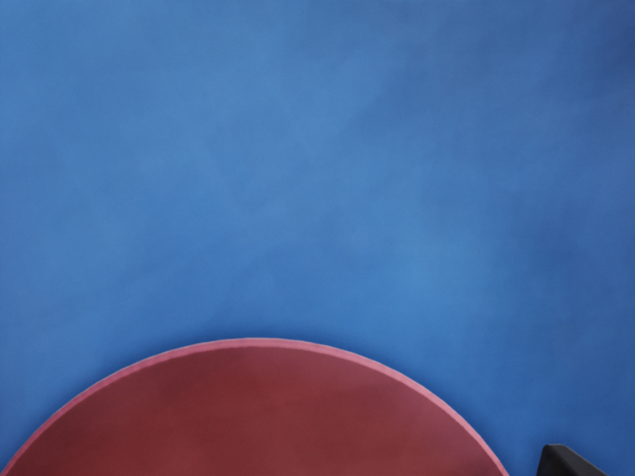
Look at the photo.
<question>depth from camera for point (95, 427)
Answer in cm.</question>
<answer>10.7 cm.</answer>
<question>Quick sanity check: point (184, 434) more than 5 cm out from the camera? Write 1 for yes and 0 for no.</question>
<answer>1</answer>
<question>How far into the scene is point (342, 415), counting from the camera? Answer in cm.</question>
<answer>10.9 cm.</answer>
